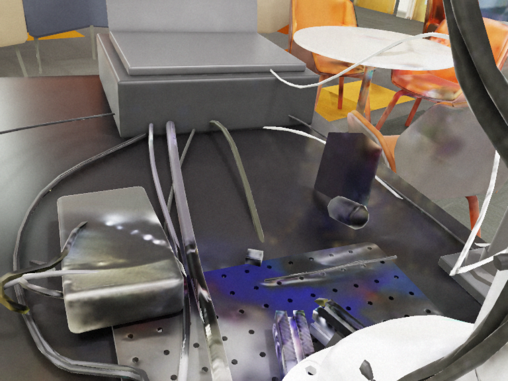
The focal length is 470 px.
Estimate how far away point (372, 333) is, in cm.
28.6
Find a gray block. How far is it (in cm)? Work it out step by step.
Pixel: (142, 261)
Edge pixels: (61, 266), (171, 248)
Size in the image = sqrt((171 - 61)^2 + (266 - 248)^2) = 111 px
Real size ≈ 9.8 cm
Depth = focal length * real size / size in the image = 470 * 9.8 / 111 = 41.5 cm
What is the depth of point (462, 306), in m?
0.486
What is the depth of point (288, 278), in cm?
46.3
